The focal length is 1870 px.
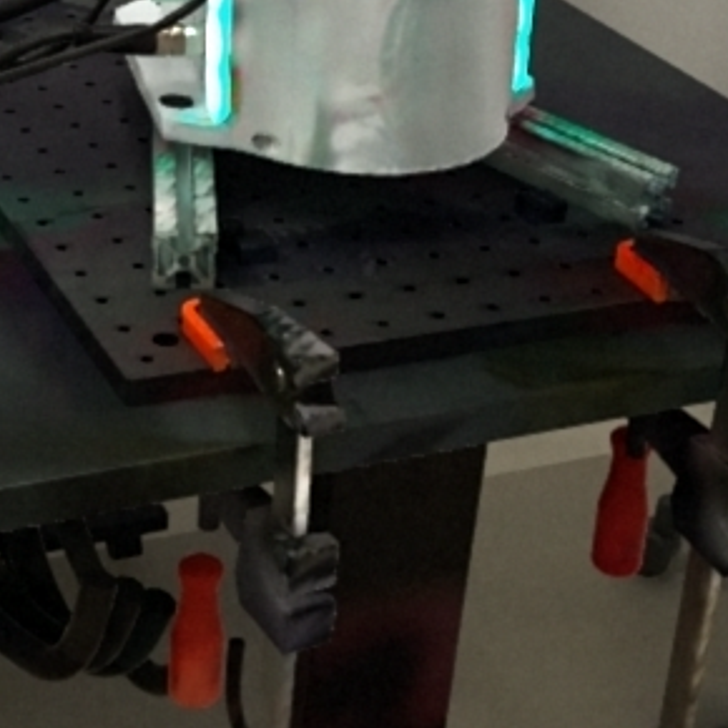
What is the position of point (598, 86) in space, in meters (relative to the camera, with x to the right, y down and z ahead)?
(0.130, -0.154, 1.054)

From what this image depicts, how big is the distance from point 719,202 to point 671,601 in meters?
1.26

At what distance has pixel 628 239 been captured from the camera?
2.782 feet

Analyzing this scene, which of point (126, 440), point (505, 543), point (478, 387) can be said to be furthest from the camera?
point (505, 543)

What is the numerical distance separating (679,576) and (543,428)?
1463 mm

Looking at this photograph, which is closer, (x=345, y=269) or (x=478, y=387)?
(x=478, y=387)

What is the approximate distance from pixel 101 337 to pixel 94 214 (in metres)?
0.11

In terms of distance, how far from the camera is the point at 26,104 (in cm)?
92.4

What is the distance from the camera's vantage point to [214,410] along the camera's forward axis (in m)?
0.70

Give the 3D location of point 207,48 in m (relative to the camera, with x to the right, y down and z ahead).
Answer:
(-0.070, -0.140, 0.835)

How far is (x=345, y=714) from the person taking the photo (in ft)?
2.92

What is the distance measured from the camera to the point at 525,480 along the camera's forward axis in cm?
231.4

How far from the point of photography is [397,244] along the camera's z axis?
82.1 cm

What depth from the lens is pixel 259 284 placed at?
2.539ft

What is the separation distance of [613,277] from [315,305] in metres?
0.14

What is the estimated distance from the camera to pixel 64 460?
0.66 meters

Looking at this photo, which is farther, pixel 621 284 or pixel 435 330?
pixel 621 284
